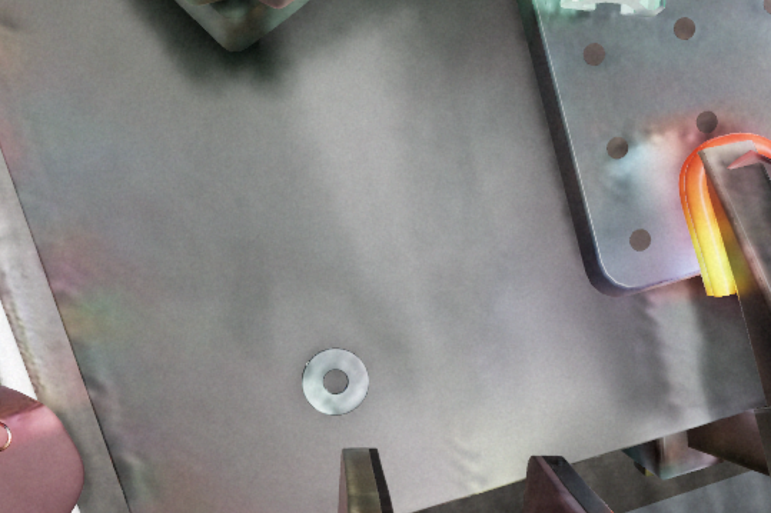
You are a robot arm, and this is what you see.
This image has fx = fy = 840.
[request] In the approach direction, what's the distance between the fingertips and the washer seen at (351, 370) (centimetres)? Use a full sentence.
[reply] Along the gripper's pointing direction, the washer seen at (351, 370) lies ahead of the fingertips by 6.9 cm.
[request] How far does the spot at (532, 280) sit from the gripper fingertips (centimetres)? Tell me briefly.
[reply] Distance from the fingertips to the spot at (532, 280): 9.0 cm.
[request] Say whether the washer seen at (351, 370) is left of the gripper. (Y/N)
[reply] Y
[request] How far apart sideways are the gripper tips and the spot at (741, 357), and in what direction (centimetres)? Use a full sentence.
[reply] The arm's lateral step to align the jaws with the spot at (741, 357) is 9.8 cm right.
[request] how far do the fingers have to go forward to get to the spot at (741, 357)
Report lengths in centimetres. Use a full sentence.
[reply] Depth-wise, along the approach, the spot at (741, 357) lies in front of the fingers by 7.4 cm.
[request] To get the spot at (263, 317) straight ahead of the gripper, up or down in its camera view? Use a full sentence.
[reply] To be aimed dead at the spot at (263, 317), I should move in my camera view up.
